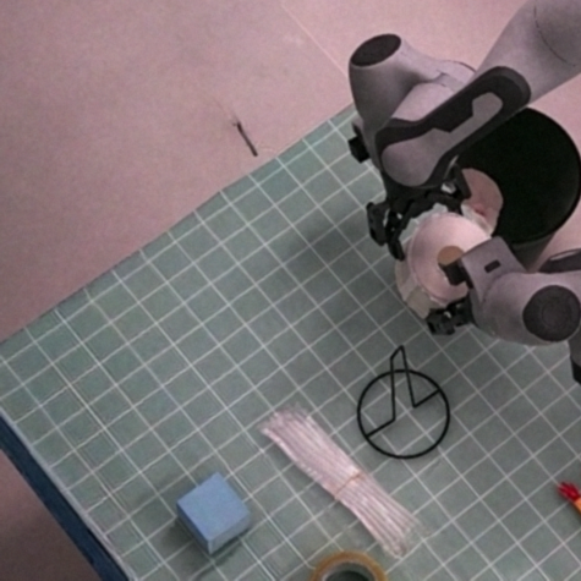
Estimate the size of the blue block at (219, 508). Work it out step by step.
Physical size ≈ 8.1 cm
Edge pixels: (190, 530), (237, 495)
Apparent size = √((237 − 190)² + (530 − 495)²) = 59 px
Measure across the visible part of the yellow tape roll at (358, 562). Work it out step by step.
Physical size ≈ 8.2 cm
Edge pixels: (317, 566), (380, 566)
Apparent size = 380 − 317 = 63 px
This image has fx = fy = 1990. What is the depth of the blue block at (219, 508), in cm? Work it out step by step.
Distance from the camera = focal length × physical size ÷ apparent size = 1990 × 8.1 ÷ 59 = 273.2 cm
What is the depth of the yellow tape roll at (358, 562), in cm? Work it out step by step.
Distance from the camera = focal length × physical size ÷ apparent size = 1990 × 8.2 ÷ 63 = 259.0 cm
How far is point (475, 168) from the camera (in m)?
3.60
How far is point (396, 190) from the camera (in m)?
2.62
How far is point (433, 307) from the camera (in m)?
2.68
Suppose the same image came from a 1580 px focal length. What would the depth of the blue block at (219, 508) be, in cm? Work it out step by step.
Distance from the camera = focal length × physical size ÷ apparent size = 1580 × 8.1 ÷ 59 = 216.9 cm
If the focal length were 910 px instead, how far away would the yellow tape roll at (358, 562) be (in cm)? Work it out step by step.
Distance from the camera = focal length × physical size ÷ apparent size = 910 × 8.2 ÷ 63 = 118.4 cm
